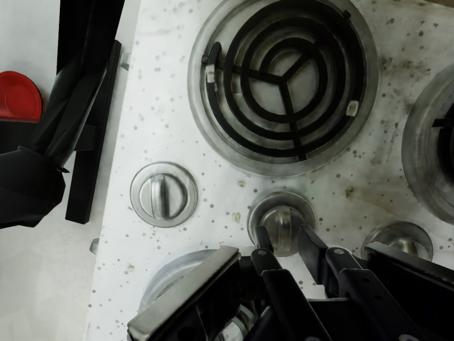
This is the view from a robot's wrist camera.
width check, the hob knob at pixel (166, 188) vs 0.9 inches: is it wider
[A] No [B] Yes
B
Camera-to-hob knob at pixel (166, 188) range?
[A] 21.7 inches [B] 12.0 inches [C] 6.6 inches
C
